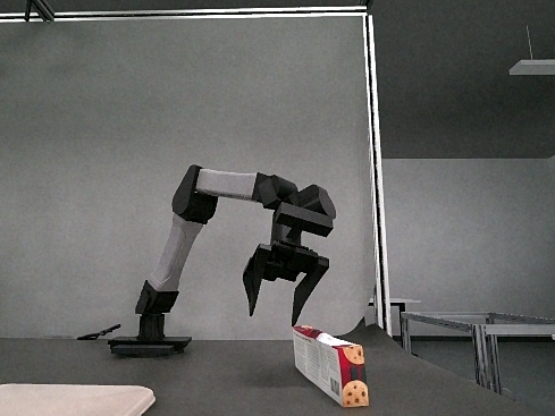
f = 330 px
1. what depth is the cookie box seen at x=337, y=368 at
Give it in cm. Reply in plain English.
I'd say 48.2 cm.
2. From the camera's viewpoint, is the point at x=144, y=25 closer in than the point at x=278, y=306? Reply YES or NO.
NO.
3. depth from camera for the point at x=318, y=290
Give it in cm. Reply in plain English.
Maybe 104.7 cm.
